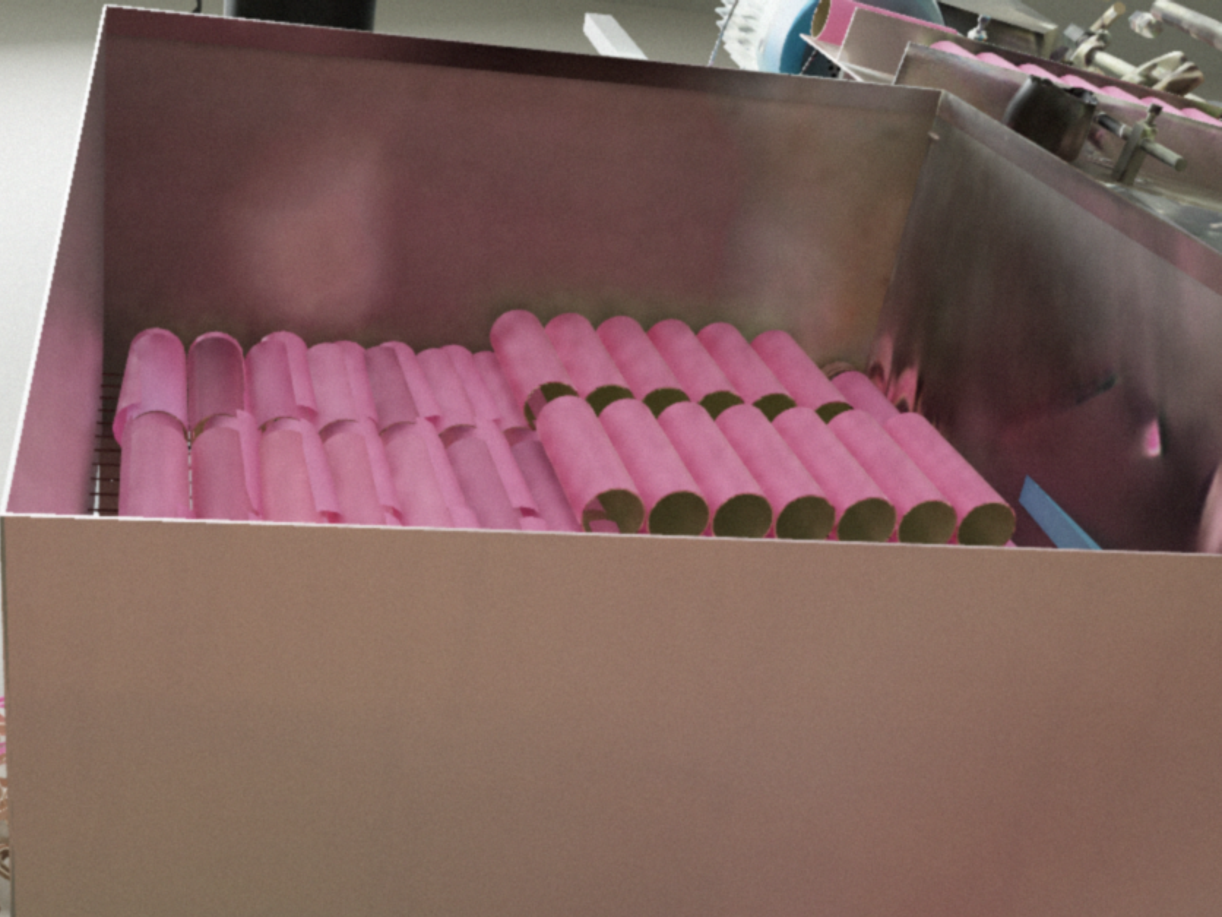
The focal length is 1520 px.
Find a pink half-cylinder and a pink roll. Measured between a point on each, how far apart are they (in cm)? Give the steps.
Pink half-cylinder: at (155, 398), depth ≈ 131.1 cm
Pink roll: at (563, 440), depth ≈ 126.4 cm
Offset across the image ≈ 35.2 cm
Depth offset = 131.1 − 126.4 = 4.7 cm
Distance = √(offset across the image² + depth offset²) = √(35.2² + 4.7²) = 35.5 cm
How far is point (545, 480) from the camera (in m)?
1.274
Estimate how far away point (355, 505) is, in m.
1.195
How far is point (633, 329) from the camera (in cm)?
147.7
